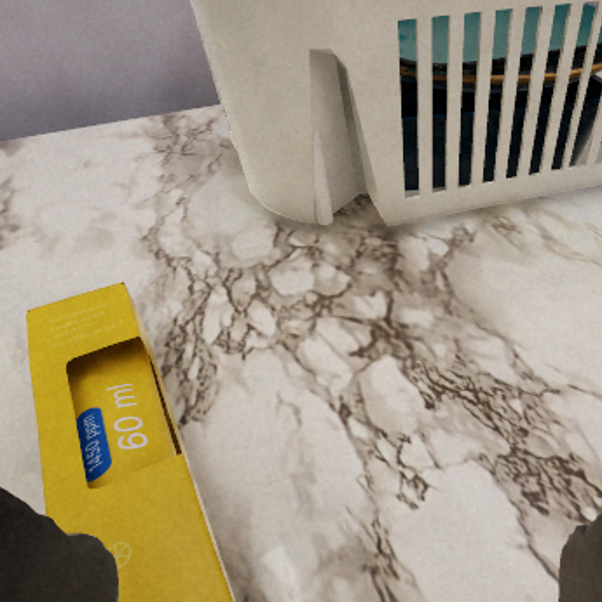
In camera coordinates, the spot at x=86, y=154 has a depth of 44.8 cm.
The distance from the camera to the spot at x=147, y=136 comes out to 46.8 cm.
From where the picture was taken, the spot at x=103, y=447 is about 19.1 cm away.
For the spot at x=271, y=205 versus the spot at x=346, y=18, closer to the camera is the spot at x=346, y=18.
